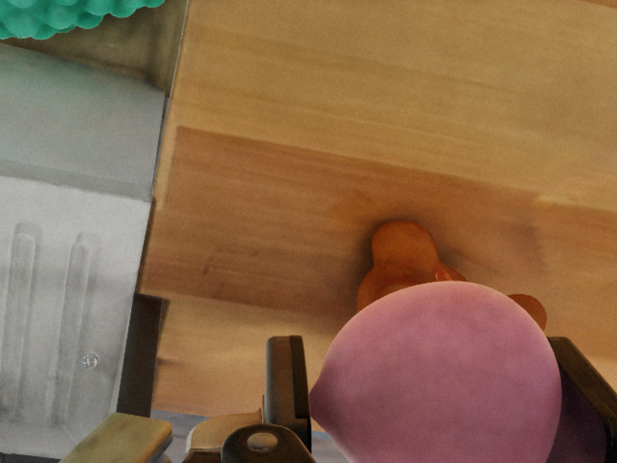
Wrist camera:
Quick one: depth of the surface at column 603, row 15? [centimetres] 23.5
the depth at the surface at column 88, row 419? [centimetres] 29.9
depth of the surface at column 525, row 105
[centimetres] 24.8
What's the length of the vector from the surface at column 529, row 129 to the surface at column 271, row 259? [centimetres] 8.9
